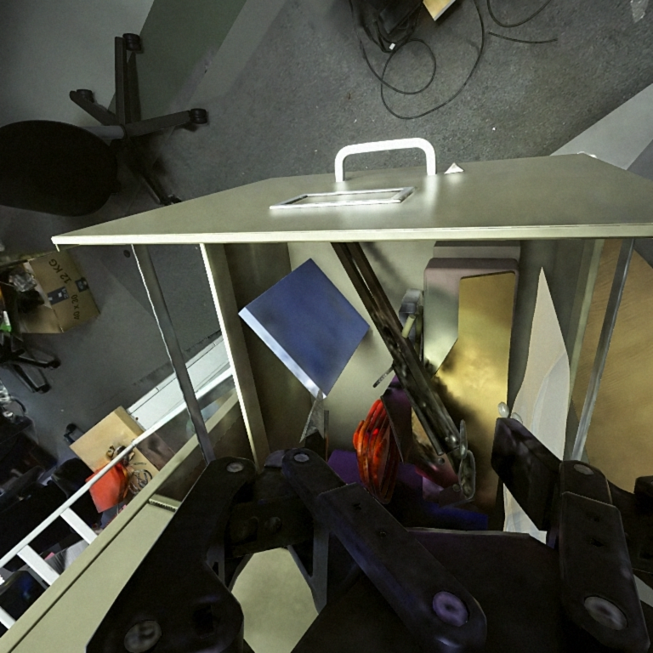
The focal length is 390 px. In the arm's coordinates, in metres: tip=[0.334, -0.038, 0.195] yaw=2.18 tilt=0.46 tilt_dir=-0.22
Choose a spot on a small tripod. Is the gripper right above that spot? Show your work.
Small tripod: pixel (377, 299)
Where the gripper would land: (458, 250)
Gap right in the image ~ -0.071 m
Gap up in the image ~ -0.060 m
Image right, in the arm's axes = (cos(yaw), sin(yaw)) = (cos(2.18), sin(2.18)) = (-0.572, 0.820)
Image up, in the arm's axes = (-sin(yaw), cos(yaw)) = (-0.820, -0.572)
Move = gap right * image right + gap up * image up = -0.071 * (-0.572, 0.820) + (-0.060) * (-0.820, -0.572) = (0.090, -0.024) m
New position = tip + move = (0.334, -0.038) + (0.090, -0.024) = (0.424, -0.062) m
Distance to move = sqrt(0.090**2 + (-0.024)**2) = 0.093 m
Lined up (within 0.02 m)? 0.093 >= 0.02, so no
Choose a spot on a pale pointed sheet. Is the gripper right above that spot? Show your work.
Pale pointed sheet: pixel (543, 386)
Where the gripper would land: (458, 250)
Gap right in the image ~ 0.077 m
Gap up in the image ~ -0.047 m
Image right, in the arm's axes = (cos(yaw), sin(yaw)) = (cos(2.18), sin(2.18)) = (-0.572, 0.820)
Image up, in the arm's axes = (-sin(yaw), cos(yaw)) = (-0.820, -0.572)
Move = gap right * image right + gap up * image up = 0.077 * (-0.572, 0.820) + (-0.047) * (-0.820, -0.572) = (-0.006, 0.090) m
New position = tip + move = (0.334, -0.038) + (-0.006, 0.090) = (0.328, 0.052) m
Distance to move = sqrt((-0.006)**2 + 0.090**2) = 0.090 m
Lined up (within 0.02 m)? 0.090 >= 0.02, so no
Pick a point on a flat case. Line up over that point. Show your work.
Flat case: pixel (434, 275)
Where the gripper would land: (458, 250)
Gap right in the image ~ -0.016 m
Gap up in the image ~ -0.014 m
Image right, in the arm's axes = (cos(yaw), sin(yaw)) = (cos(2.18), sin(2.18)) = (-0.572, 0.820)
Image up, in the arm's axes = (-sin(yaw), cos(yaw)) = (-0.820, -0.572)
Move = gap right * image right + gap up * image up = -0.016 * (-0.572, 0.820) + (-0.014) * (-0.820, -0.572) = (0.021, -0.005) m
New position = tip + move = (0.334, -0.038) + (0.021, -0.005) = (0.355, -0.043) m
Distance to move = sqrt(0.021**2 + (-0.005)**2) = 0.022 m
Lined up to begin with (within 0.02 m)? 0.022 >= 0.02, so no
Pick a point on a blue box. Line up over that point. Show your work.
Blue box: pixel (292, 316)
Where the gripper would land: (458, 250)
Gap right in the image ~ -0.159 m
Gap up in the image ~ -0.085 m
Image right, in the arm's axes = (cos(yaw), sin(yaw)) = (cos(2.18), sin(2.18)) = (-0.572, 0.820)
Image up, in the arm's axes = (-sin(yaw), cos(yaw)) = (-0.820, -0.572)
Move = gap right * image right + gap up * image up = -0.159 * (-0.572, 0.820) + (-0.085) * (-0.820, -0.572) = (0.161, -0.082) m
New position = tip + move = (0.334, -0.038) + (0.161, -0.082) = (0.495, -0.120) m
Distance to move = sqrt(0.161**2 + (-0.082)**2) = 0.181 m
Lined up to begin with (within 0.02 m)? 0.181 >= 0.02, so no
